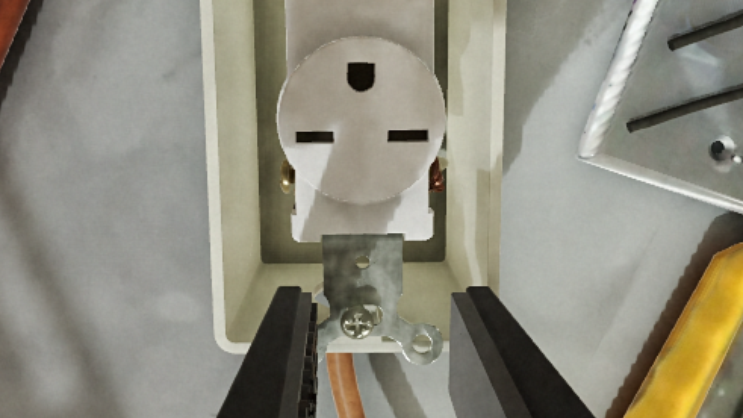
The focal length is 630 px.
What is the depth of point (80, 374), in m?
0.188
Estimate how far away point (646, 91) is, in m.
0.171
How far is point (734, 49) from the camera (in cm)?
17.0
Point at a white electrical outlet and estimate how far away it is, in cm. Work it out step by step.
Pixel: (379, 117)
Edge pixels: (277, 106), (444, 104)
Size in pixels = sqrt((444 - 277)^2 + (106 - 104)^2) = 167 px
True size ≈ 3.2 cm
Depth = focal length * true size / size in pixels = 630 * 3.2 / 167 = 12.1 cm
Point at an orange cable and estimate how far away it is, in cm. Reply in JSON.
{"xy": [344, 373], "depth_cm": 16.4}
